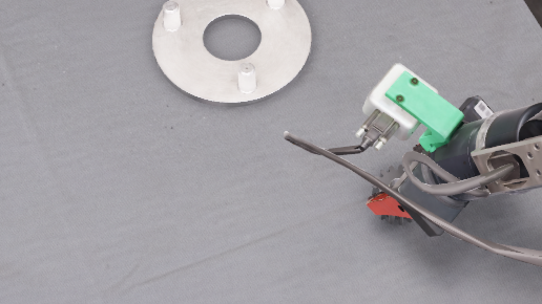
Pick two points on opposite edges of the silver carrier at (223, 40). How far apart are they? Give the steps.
Real span ≈ 13.7 cm
Edge pixels: (152, 40), (311, 40)
Apparent span = 311 - 152 = 159 px
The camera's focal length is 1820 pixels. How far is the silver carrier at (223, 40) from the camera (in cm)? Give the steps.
Distance = focal length · real span / apparent span = 1820 · 13.7 / 159 = 156.8 cm
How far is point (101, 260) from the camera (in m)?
1.446
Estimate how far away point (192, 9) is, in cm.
158.5
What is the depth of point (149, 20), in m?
1.588
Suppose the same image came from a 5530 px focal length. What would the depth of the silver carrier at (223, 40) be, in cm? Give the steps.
Distance = focal length · real span / apparent span = 5530 · 13.7 / 159 = 476.5 cm
